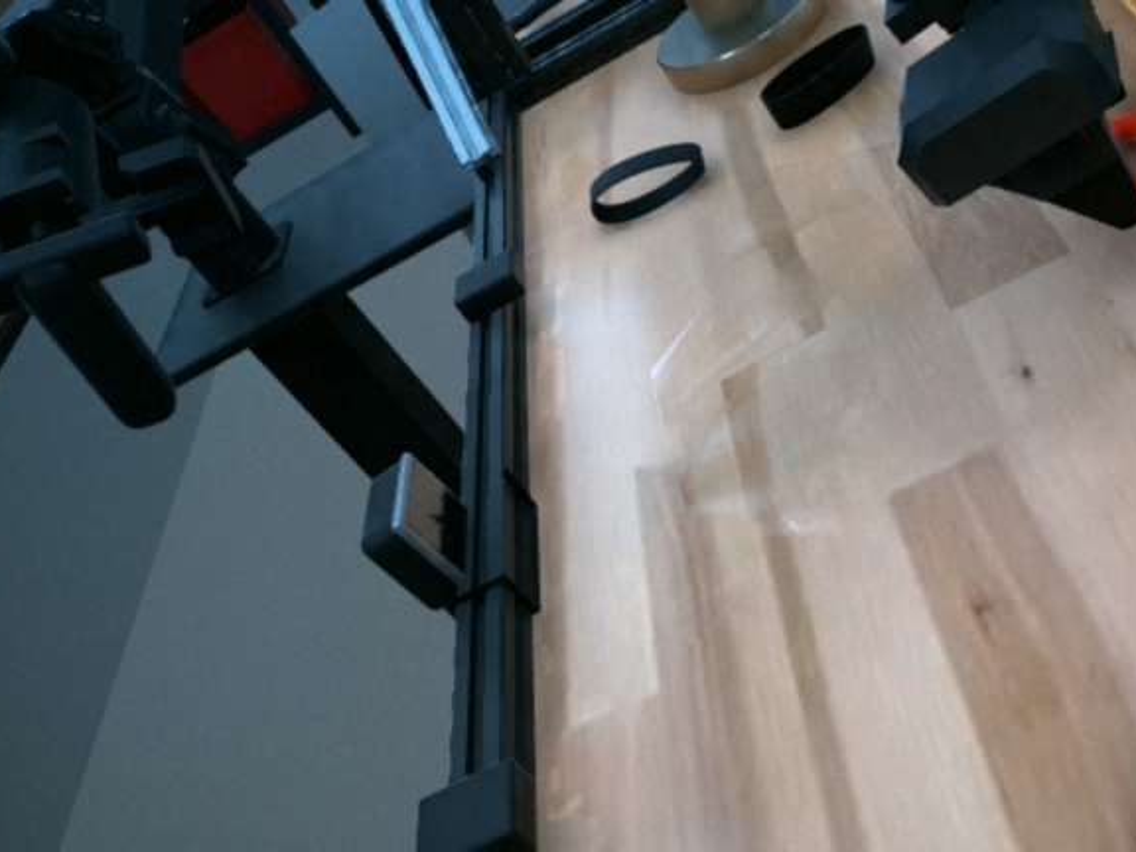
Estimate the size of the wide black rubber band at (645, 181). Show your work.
True size ~ 6.1 cm
Edges: (590, 209), (702, 153)
Size in pixels = sqrt((702 - 590)**2 + (209 - 153)**2) = 125 px
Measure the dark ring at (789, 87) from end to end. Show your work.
True size ~ 6.1 cm
Edges: (771, 114), (871, 39)
Size in pixels = sqrt((871 - 771)**2 + (114 - 39)**2) = 125 px
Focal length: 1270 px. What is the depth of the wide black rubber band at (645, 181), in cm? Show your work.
Depth = focal length * true size / size in pixels = 1270 * 6.1 / 125 = 62.0 cm
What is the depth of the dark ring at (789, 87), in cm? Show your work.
Depth = focal length * true size / size in pixels = 1270 * 6.1 / 125 = 62.0 cm
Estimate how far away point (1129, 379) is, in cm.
39.1
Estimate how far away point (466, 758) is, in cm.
38.5
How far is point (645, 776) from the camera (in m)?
0.372
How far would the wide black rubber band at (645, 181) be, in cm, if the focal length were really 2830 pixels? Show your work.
Depth = focal length * true size / size in pixels = 2830 * 6.1 / 125 = 138.1 cm
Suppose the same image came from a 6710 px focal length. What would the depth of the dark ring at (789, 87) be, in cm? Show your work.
Depth = focal length * true size / size in pixels = 6710 * 6.1 / 125 = 327.4 cm
